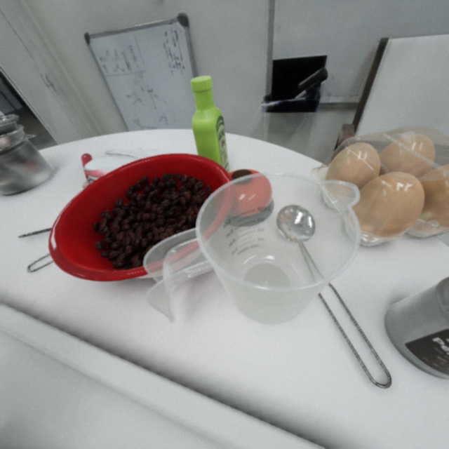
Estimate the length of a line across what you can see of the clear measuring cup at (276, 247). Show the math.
Real size ~ 9.9 cm
Edge pixels: (154, 246), (358, 249)
Size in the image = sqrt((358 - 154)**2 + (249 - 246)**2) = 204 px
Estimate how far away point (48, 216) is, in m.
0.269
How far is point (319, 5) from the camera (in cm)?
64.0
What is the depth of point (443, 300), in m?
0.096
